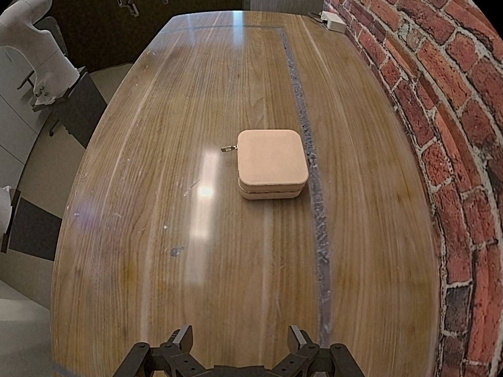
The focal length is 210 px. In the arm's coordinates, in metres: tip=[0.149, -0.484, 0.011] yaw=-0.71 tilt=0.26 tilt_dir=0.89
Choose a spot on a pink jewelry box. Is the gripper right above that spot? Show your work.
Pink jewelry box: pixel (264, 159)
Going straight down, the gripper lands at: (241, 316)
Offset right in the picture ≈ 0.032 m
Offset up in the picture ≈ 0.212 m
Picture right, in the arm's axes = (cos(yaw), sin(yaw)) = (cos(-0.71), sin(-0.71)) = (0.758, -0.652)
Picture up, in the arm's axes = (-sin(yaw), cos(yaw)) = (0.652, 0.758)
Move = offset right × picture right + offset up × picture up = 0.032 × (0.758, -0.652) + 0.212 × (0.652, 0.758) = (0.162, 0.140) m
Target = tip + move = (0.149, -0.484) + (0.162, 0.140) = (0.311, -0.344) m
Length of the move = √(0.162² + 0.140²) = 0.214 m
Lined up (within 0.02 m)? 0.214 ≥ 0.02, so no
